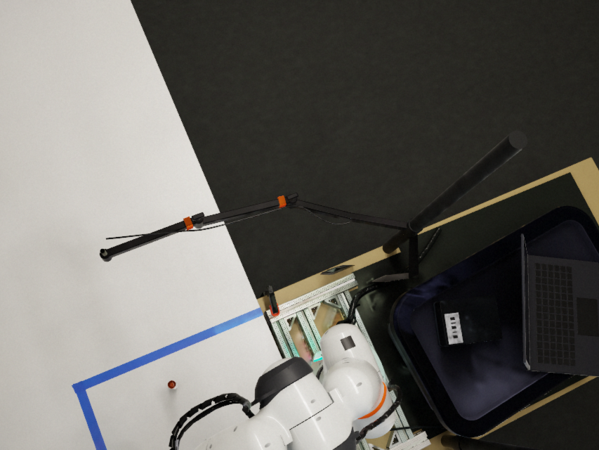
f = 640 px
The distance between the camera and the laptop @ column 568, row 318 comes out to 5.6 feet.
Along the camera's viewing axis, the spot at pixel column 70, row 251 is 5.7 feet out.
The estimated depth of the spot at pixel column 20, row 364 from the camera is 5.4 feet.
